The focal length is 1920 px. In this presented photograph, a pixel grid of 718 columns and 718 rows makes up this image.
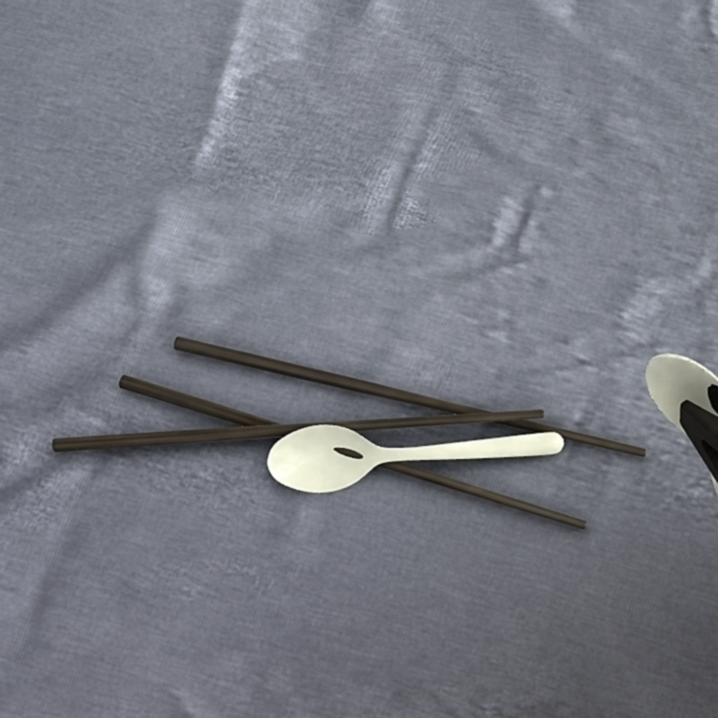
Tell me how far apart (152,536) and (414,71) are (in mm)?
307

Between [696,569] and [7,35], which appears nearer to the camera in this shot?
[696,569]

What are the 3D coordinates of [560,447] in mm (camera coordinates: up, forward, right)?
(-45, 969, 102)

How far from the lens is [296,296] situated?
1.012 metres

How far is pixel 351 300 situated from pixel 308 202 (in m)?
0.064

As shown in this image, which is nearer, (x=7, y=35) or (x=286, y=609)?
(x=286, y=609)

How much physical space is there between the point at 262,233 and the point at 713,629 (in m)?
0.315

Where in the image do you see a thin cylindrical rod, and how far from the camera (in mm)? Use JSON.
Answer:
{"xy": [166, 397], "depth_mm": 979}

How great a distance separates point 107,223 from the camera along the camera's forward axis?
1032 mm

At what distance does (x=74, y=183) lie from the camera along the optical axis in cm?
104.3

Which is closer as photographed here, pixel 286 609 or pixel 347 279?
pixel 286 609

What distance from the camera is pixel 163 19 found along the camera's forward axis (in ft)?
3.580

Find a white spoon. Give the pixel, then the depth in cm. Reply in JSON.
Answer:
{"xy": [308, 456], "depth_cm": 96.5}

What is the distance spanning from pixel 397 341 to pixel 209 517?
0.136m

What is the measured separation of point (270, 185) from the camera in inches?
41.02

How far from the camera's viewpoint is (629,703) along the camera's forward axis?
2.998ft

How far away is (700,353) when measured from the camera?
996 mm

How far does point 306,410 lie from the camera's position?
3.223 ft

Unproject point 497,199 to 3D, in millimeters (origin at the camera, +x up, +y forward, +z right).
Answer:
(86, 1037, 75)
